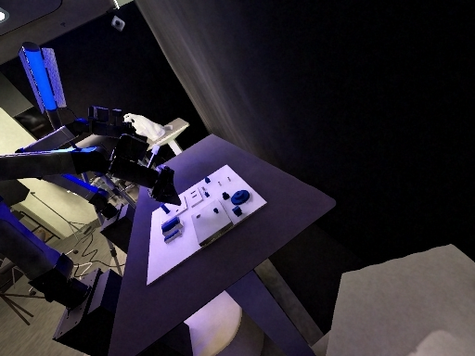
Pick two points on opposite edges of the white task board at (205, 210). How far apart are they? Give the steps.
Real size ≈ 38.5 cm
Endpoints: (149, 250), (246, 182)
Size in pixels = √((246 − 149)² + (250 − 182)²) = 118 px
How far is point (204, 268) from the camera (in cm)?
47.0
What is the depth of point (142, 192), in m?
1.129
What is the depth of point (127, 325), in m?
0.440
